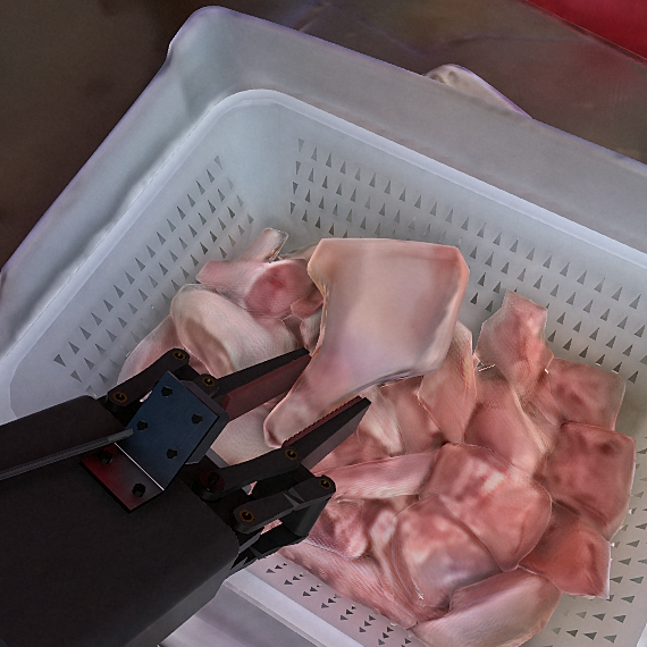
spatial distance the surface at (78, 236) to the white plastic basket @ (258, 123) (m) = 0.128
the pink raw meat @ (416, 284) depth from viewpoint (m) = 0.438
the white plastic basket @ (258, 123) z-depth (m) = 0.492
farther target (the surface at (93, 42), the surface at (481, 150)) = surface at (93, 42)
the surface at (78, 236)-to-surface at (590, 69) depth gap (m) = 0.157
